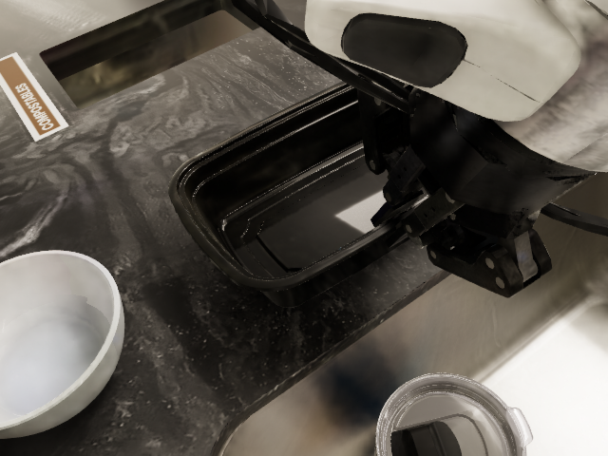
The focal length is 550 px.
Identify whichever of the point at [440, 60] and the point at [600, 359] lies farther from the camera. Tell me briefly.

Farther: the point at [600, 359]

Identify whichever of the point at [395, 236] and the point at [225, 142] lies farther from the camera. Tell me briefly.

Farther: the point at [225, 142]

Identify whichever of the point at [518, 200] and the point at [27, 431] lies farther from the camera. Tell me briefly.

Farther: the point at [27, 431]

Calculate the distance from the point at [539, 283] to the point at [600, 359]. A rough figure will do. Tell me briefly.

I'd say 0.08 m.

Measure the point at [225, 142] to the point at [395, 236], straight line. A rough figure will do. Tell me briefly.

It comes to 0.15 m.

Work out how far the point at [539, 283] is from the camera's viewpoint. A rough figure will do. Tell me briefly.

I'd say 0.47 m.

